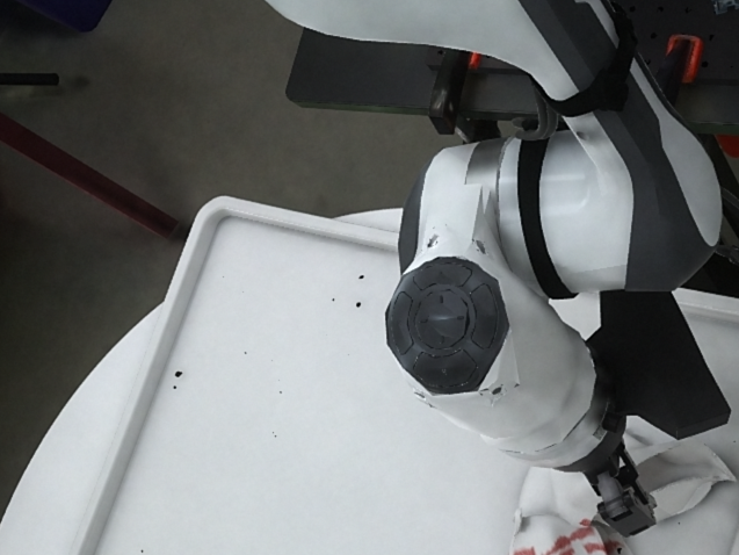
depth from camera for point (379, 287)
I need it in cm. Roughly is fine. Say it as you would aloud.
one hundred nineteen centimetres
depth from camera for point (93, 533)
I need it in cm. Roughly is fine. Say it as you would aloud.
one hundred twenty-three centimetres
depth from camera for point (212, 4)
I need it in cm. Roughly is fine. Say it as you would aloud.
two hundred forty-five centimetres
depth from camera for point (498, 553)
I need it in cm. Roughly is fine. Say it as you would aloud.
one hundred four centimetres
